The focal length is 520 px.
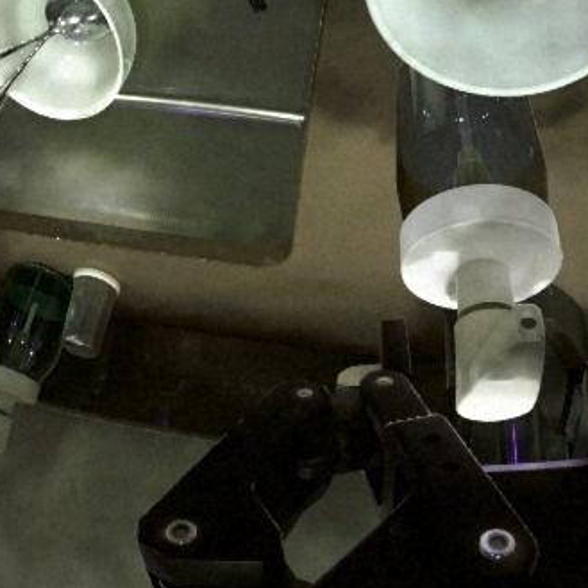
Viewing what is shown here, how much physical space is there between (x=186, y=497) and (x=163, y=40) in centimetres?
46.2

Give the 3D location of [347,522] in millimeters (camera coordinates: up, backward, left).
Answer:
(-215, -458, -44)

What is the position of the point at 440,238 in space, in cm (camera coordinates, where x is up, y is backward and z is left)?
(1.8, -16.1, -4.7)

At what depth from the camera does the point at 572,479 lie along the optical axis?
0.083 metres

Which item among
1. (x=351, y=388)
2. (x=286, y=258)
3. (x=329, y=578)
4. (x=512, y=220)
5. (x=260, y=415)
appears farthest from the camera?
(x=286, y=258)

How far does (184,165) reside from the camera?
0.470 meters

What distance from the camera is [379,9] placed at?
0.466ft

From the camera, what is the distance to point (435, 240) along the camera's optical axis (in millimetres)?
163

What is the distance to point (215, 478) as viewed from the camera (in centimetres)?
8.9

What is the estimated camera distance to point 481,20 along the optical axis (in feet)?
0.577

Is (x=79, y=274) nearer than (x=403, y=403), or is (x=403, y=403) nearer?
(x=403, y=403)

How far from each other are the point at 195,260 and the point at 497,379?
313mm

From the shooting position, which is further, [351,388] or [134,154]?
[134,154]

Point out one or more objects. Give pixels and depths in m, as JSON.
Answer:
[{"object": "soap dispenser", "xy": [24, 340], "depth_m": 0.414}]

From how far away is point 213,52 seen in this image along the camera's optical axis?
449 mm

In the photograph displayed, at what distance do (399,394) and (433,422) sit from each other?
0.73 inches

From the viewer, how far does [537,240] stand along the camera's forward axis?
156mm

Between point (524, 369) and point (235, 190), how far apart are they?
0.373m
